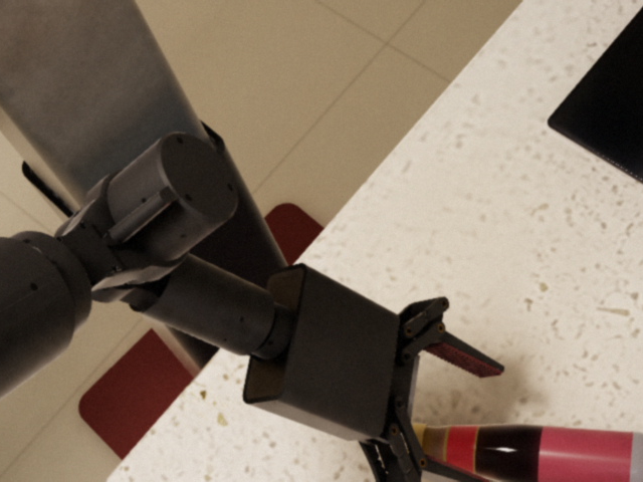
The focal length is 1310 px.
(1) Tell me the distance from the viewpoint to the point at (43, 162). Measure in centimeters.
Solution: 112.1
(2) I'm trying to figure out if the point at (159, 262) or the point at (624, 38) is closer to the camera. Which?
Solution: point at (159, 262)
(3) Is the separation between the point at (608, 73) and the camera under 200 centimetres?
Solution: yes
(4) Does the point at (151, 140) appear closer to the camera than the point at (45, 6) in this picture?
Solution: no
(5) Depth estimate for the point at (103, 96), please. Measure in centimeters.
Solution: 109.8
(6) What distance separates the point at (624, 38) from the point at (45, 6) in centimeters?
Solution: 53.4
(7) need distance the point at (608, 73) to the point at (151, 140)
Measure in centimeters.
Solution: 42.0
